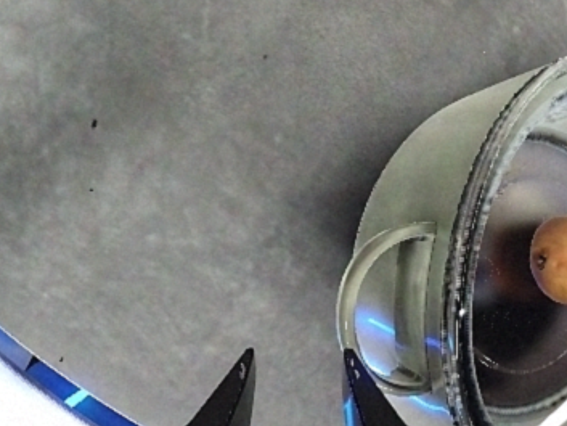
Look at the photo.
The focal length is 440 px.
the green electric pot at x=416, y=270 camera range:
17.1 centimeters.
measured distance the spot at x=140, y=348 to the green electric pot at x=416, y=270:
18.2 centimeters.
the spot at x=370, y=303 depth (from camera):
21.7 centimeters.
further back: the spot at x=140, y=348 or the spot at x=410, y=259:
The spot at x=140, y=348.
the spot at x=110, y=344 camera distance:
26.0 centimeters.
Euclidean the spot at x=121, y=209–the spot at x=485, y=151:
21.1 centimeters.
